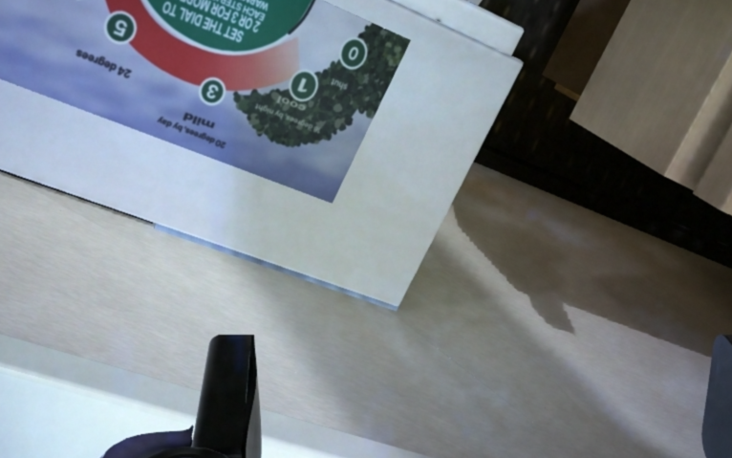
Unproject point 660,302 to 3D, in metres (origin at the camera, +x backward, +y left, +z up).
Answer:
(-0.759, -0.215, -0.054)

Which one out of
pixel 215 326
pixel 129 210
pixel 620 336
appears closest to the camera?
pixel 215 326

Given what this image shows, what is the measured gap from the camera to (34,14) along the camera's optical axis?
1.213 ft

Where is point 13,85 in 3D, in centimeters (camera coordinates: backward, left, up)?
(-37.8, 13.1, 5.3)

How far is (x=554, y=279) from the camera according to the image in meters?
0.668

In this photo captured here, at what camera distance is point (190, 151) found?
1.330 ft

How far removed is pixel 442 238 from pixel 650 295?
8.43 inches

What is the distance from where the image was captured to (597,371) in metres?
0.517

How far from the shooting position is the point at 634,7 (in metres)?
0.510

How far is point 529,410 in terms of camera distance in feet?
1.379

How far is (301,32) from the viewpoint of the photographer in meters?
0.399

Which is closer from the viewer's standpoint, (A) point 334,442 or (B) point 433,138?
(A) point 334,442

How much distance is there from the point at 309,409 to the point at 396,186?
0.442 feet

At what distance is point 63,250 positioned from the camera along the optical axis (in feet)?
1.159

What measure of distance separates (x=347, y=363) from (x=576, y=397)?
136 mm

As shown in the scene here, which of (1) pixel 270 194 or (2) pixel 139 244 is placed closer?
(2) pixel 139 244

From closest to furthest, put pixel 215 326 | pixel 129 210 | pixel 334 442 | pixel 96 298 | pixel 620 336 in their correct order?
1. pixel 334 442
2. pixel 96 298
3. pixel 215 326
4. pixel 129 210
5. pixel 620 336

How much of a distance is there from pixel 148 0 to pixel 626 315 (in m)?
0.406

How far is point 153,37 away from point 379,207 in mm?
119

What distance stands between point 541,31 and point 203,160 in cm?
73.7

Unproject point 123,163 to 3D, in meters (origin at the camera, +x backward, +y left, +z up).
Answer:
(-0.400, 0.095, 0.025)

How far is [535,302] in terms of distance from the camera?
589 millimetres

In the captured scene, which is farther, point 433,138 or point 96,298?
point 433,138
